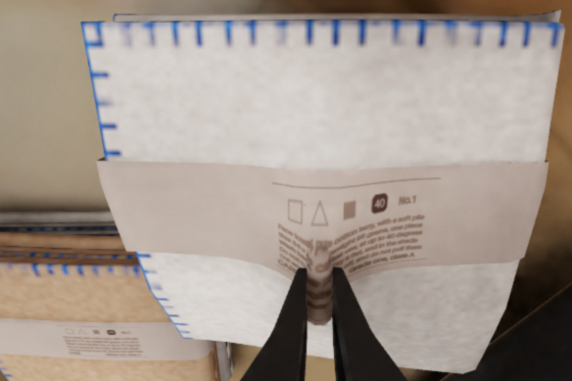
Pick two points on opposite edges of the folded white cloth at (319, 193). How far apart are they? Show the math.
Actual span ~ 16.8 cm
Edge pixels: (104, 195), (543, 191)
Span in pixels = sqrt((543 - 104)**2 + (195 - 191)**2) = 439 px
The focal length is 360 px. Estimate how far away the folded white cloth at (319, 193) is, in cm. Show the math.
Depth = focal length * actual span / span in pixels = 360 * 16.8 / 439 = 13.8 cm
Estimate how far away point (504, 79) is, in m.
0.124
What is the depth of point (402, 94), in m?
0.124
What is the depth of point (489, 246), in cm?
14.3
